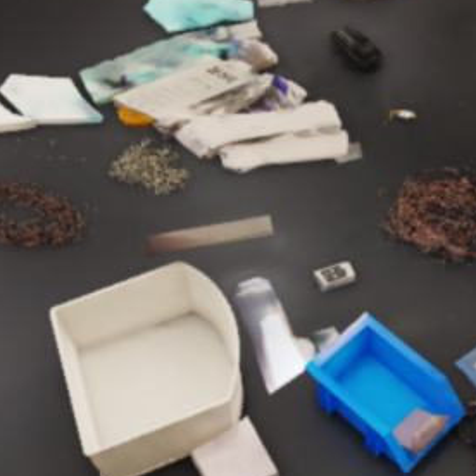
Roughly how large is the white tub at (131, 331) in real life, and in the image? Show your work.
Physical size ≈ 26.1 cm
Edges: (121, 283), (185, 457)
Size in the image = sqrt((185 - 121)^2 + (457 - 283)^2) = 185 px
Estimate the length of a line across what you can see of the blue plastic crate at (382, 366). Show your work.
Physical size ≈ 13.3 cm
Edges: (352, 423), (419, 355)
Size in the image = sqrt((419 - 352)^2 + (423 - 355)^2) = 95 px
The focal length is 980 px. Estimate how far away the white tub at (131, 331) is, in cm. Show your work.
Distance from the camera = focal length * physical size / size in the image = 980 * 26.1 / 185 = 138.3 cm
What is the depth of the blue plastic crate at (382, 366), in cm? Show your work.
Distance from the camera = focal length * physical size / size in the image = 980 * 13.3 / 95 = 137.2 cm
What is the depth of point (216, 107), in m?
1.73
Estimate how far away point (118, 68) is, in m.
1.81
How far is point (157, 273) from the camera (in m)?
1.40
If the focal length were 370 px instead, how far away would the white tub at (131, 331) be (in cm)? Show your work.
Distance from the camera = focal length * physical size / size in the image = 370 * 26.1 / 185 = 52.2 cm
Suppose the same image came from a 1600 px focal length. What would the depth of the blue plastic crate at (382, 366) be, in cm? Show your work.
Distance from the camera = focal length * physical size / size in the image = 1600 * 13.3 / 95 = 224.0 cm
